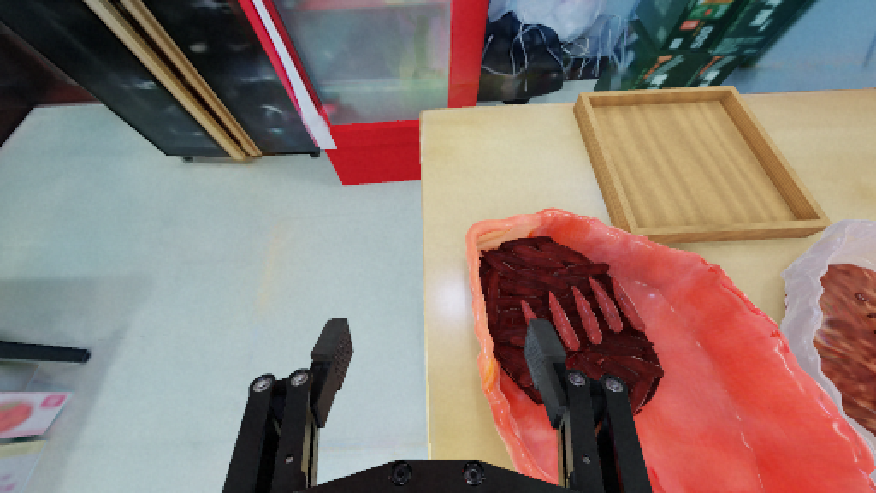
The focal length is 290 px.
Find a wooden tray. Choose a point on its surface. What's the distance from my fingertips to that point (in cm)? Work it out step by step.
Where the fingertips would meet: at (438, 339), depth: about 11.5 cm
Wooden tray: at (700, 96), depth: about 38.0 cm
Ahead = object depth - fingertip depth = 38.0 - 11.5 = 26.5 cm
Right of the fingertips: about 34.6 cm
Down from the fingertips: about -23.4 cm
Straight-line distance = sqrt(ahead^2 + right^2 + down^2) = sqrt(26.5^2 + 34.6^2 + (-23.4)^2) = 49.5 cm
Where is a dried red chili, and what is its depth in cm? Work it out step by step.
Position in the image: (611, 314)
Edge pixels: (593, 279), (619, 331)
Size in the image = sqrt((619 - 593)^2 + (331 - 279)^2) = 58 px
True size: about 4.8 cm
Depth = focal length * true size / size in the image = 290 * 4.8 / 58 = 24.0 cm
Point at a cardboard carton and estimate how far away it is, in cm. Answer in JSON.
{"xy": [751, 31], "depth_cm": 104.3}
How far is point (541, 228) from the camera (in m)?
0.29
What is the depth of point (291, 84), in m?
0.82
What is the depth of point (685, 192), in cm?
32.7
